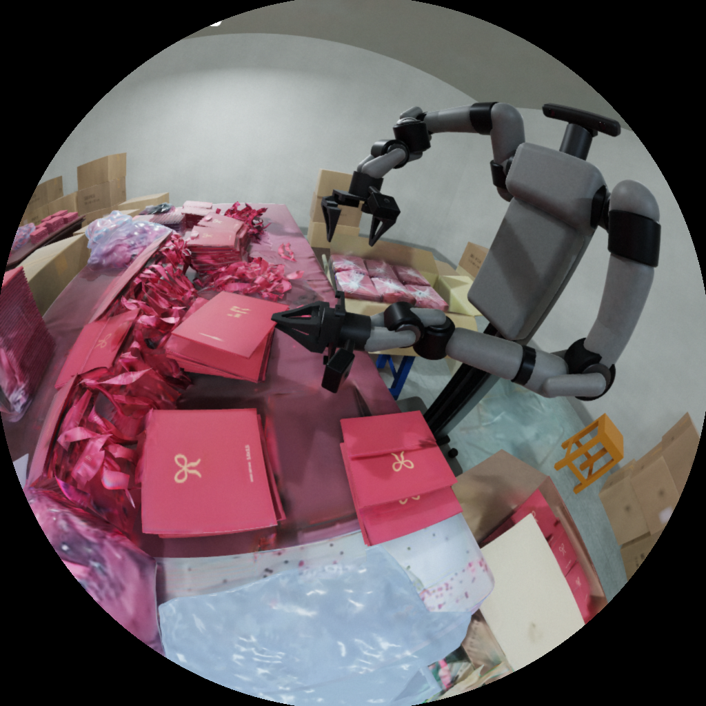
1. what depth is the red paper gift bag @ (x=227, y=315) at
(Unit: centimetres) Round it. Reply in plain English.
I'd estimate 34 cm.
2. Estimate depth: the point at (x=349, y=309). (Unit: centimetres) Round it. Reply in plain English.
81 cm.
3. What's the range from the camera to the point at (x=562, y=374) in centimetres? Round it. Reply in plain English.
Around 28 cm.
